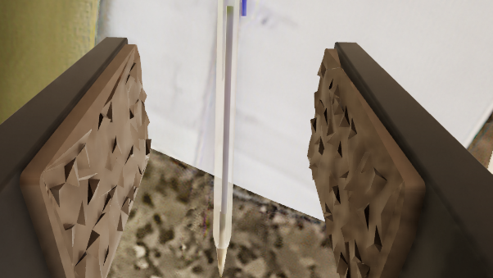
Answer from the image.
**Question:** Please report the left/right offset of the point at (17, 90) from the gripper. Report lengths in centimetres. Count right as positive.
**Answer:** -7.4

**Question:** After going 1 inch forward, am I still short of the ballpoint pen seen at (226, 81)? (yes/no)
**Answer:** yes

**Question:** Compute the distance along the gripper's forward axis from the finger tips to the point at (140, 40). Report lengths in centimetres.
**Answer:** 8.1

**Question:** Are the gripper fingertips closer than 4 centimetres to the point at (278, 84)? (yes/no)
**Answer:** no

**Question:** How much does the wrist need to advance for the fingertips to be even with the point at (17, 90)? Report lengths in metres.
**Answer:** 0.053

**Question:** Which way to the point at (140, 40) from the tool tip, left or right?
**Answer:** left

